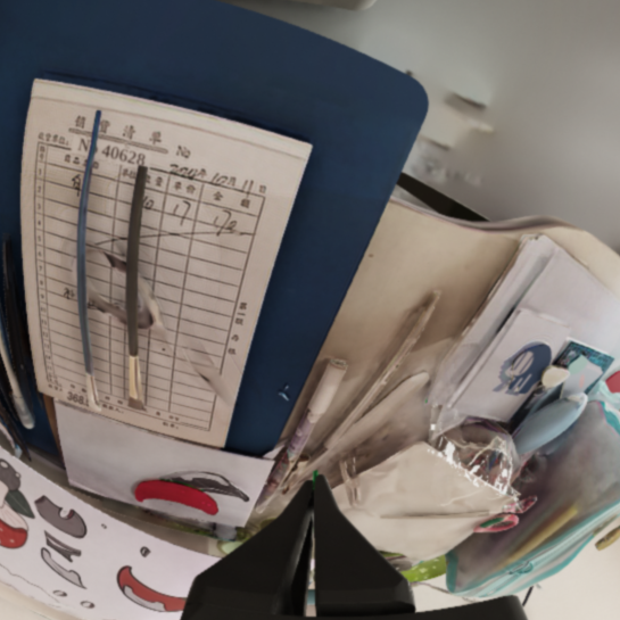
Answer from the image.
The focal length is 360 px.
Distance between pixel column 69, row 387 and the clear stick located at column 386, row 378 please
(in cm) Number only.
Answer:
18.1
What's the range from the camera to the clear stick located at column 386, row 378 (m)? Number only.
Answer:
0.190
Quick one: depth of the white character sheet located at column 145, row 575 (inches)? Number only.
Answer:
7.3
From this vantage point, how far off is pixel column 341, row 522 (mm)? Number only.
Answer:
89
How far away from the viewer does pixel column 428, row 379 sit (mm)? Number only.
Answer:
197
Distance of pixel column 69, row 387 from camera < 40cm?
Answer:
Yep.
